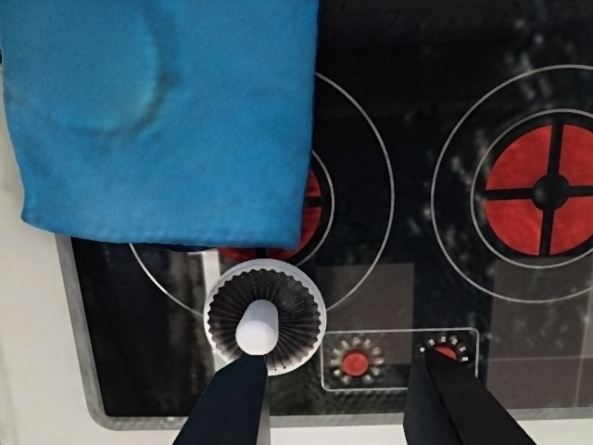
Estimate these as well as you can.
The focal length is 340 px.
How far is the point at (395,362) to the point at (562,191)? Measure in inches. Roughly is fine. That's roughly 4 inches.
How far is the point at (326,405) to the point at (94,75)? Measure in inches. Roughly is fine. That's roughly 6 inches.
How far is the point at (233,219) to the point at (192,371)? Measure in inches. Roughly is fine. That's roughly 3 inches.
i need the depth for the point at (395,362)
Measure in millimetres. The depth is 148 millimetres.
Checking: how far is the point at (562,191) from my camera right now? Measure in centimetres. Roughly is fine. About 13 centimetres.
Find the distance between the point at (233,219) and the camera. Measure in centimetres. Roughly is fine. Depth: 13 centimetres.
